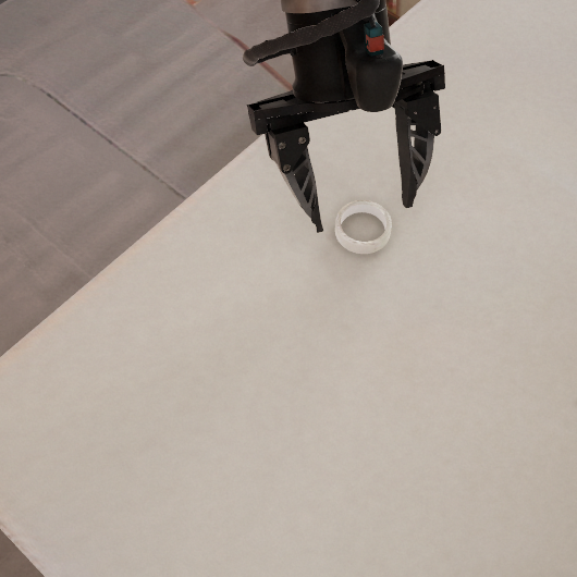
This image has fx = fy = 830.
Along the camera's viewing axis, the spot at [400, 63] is 20 inches out.
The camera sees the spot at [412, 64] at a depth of 24 inches.
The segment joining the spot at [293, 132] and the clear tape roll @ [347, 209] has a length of 4 inches.
